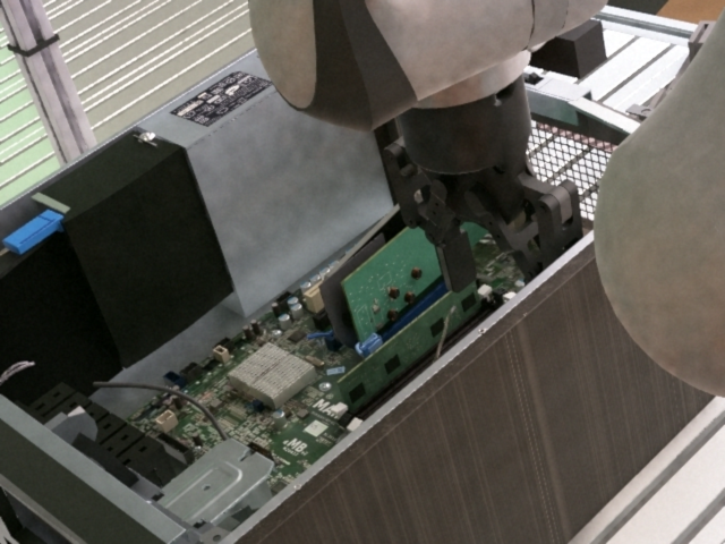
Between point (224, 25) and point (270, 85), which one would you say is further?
point (224, 25)

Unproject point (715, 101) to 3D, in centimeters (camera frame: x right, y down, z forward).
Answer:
(11.0, -5.3, 45.5)

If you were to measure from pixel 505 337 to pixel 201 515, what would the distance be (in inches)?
7.86

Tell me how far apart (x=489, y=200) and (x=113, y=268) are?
0.993ft

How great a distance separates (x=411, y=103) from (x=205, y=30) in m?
0.94

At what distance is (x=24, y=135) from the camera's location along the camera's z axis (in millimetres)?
1478

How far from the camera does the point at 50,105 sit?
1.26 m

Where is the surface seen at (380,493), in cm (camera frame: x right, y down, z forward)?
(0.9, 11.2, 73.7)

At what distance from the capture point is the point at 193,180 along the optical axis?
1046 millimetres

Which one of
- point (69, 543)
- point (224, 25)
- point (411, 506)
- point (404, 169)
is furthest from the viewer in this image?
point (224, 25)

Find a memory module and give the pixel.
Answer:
(361,384)

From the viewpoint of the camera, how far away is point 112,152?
104.8 centimetres

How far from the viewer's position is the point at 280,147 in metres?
1.09

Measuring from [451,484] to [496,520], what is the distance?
0.176 feet

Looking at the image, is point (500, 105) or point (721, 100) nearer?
point (721, 100)

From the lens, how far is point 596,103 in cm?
95.4

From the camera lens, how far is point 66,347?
102.6 centimetres

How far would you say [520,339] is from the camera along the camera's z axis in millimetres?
781
